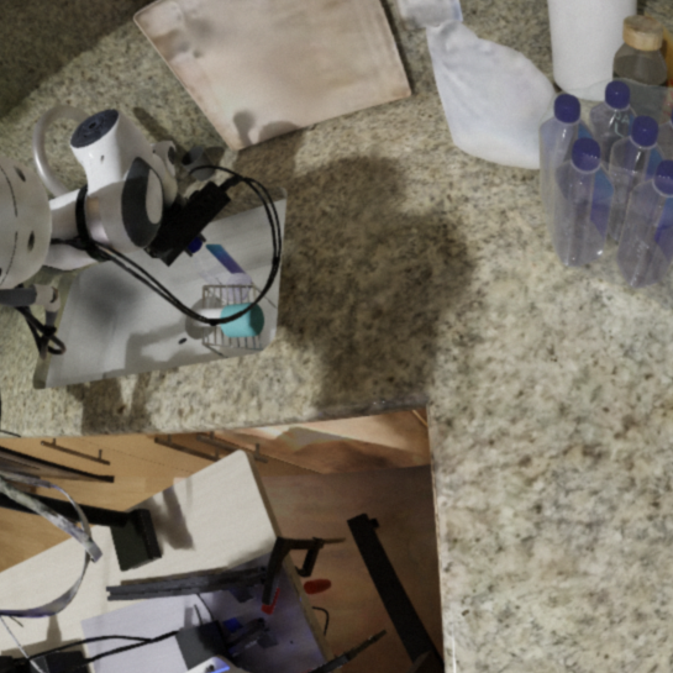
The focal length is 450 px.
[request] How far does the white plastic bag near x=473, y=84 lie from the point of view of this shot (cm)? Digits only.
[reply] 46.3
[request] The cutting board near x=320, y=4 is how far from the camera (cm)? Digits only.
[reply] 58.0
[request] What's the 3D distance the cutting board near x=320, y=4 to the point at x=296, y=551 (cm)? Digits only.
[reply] 144.6
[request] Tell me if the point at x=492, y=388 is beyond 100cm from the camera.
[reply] no
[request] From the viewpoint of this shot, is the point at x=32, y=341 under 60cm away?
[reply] no
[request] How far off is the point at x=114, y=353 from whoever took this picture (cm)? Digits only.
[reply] 109.3
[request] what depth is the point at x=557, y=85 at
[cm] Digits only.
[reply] 63.6
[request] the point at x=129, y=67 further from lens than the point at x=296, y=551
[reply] no
